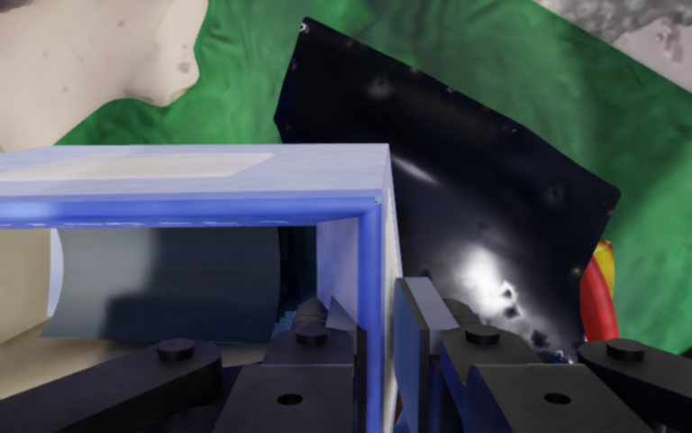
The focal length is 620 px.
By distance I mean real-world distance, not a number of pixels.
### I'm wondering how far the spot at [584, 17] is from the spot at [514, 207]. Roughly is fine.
Roughly 10 inches.

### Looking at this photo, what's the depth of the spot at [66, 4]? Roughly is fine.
Roughly 19 inches.

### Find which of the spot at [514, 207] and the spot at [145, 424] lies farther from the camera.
The spot at [514, 207].

